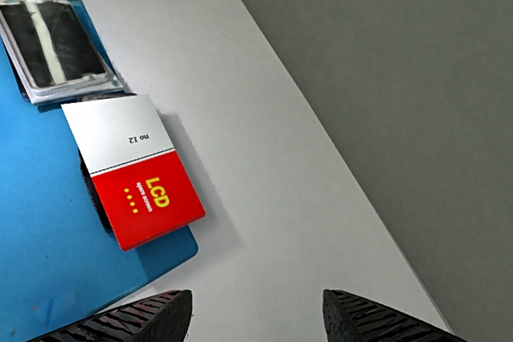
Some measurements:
<question>In the wrist view, how should the gripper be shifted to sit in line with the spot at column 169, row 158, in millimetres? Answer in a sentence.</question>
<answer>Pointing the fingers straight at the spot at column 169, row 158 calls for a shift of 113 mm to the left and 28 mm up.</answer>
<question>How do I get my jaws over to the phone at column 38, row 44? Need all three directions. Answer in millimetres. Answer in a sentence.</question>
<answer>For the tool tip to get to the phone at column 38, row 44, move it 280 mm to the left, 161 mm up and 277 mm forward.</answer>
<question>how much do we shift the wrist sideways to center the fingers on the flat rectangular slab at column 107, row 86
Answer in millimetres. Answer in a sentence.</question>
<answer>Lining my fingers up with the flat rectangular slab takes a sideways move of 207 mm to the left.</answer>
<question>Lateral offset, tool tip to the spot at column 63, row 96, in millimetres? Answer in a sentence.</question>
<answer>The arm's lateral step to align the jaws with the spot at column 63, row 96 is 241 mm to the left.</answer>
<question>You're looking through the wrist camera. How would you move to aim straight at the spot at column 80, row 105, in millimetres? Answer in a sentence.</question>
<answer>Lining the jaws up with the spot at column 80, row 105 requires a translation of 208 mm to the left and 85 mm up.</answer>
<question>How far should the end effector advance along its axis to be level with the flat rectangular slab, in millimetres? Answer in a sentence.</question>
<answer>For the fingertips to be even with the flat rectangular slab, the arm must advance 288 mm.</answer>
<question>From the camera's perspective on the wrist, up or down to point at the flat rectangular slab? Answer in a sentence.</question>
<answer>From the wrist cam's viewpoint, getting the tool on the flat rectangular slab means going up.</answer>
